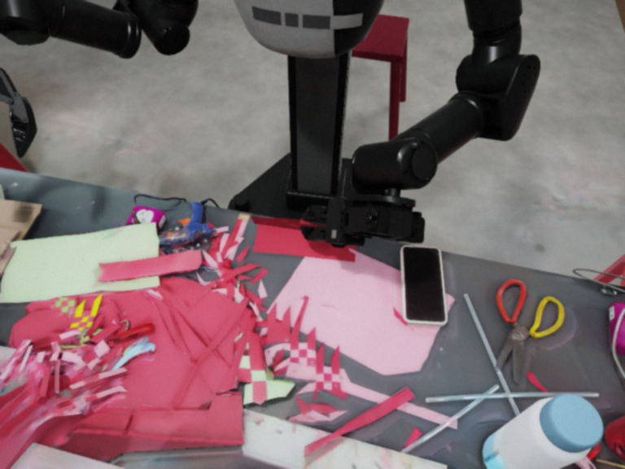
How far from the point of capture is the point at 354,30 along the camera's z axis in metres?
0.78

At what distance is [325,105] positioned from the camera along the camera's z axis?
46.63 inches

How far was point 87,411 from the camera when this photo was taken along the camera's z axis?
754 mm

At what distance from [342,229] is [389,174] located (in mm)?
121

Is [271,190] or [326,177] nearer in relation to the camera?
[326,177]

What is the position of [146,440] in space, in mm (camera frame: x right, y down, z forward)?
(-260, 324, 729)

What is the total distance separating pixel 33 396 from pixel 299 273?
19.46 inches

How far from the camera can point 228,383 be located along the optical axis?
780 mm

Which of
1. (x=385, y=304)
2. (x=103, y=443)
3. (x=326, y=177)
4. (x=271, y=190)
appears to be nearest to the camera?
(x=103, y=443)

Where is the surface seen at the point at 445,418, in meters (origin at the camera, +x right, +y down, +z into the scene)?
(0.220, 0.303, 0.766)

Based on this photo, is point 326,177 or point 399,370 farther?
point 326,177

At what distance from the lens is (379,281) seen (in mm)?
918

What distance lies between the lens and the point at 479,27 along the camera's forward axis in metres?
0.75

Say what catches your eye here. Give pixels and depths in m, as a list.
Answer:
- green paper sheet (114, 243): 0.923 m
- paper slivers (325, 413): 0.771 m
- stacked red paper (70, 438): 0.730 m
- red paper strip (139, 269): 0.902 m

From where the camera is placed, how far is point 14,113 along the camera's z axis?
72.0 cm

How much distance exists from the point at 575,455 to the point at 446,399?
0.24 m

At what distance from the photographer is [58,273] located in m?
0.91

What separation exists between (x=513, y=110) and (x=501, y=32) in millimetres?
128
